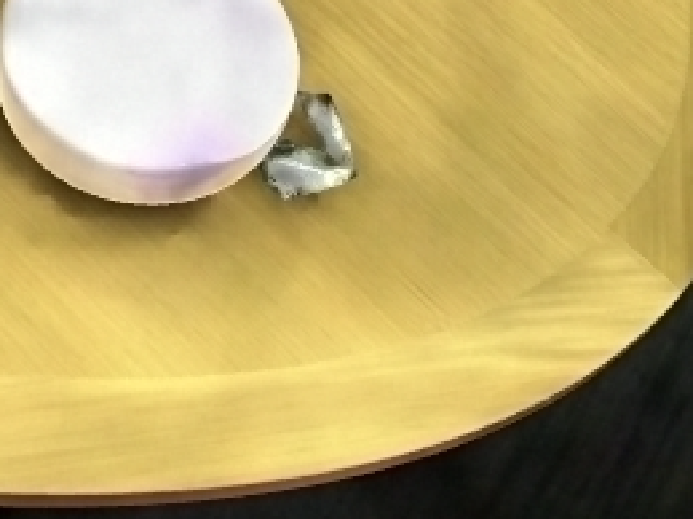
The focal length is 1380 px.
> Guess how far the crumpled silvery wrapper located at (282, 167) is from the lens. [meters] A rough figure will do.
0.40 m
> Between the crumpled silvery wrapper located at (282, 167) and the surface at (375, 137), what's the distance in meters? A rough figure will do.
0.04 m
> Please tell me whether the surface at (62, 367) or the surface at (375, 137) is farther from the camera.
the surface at (375, 137)
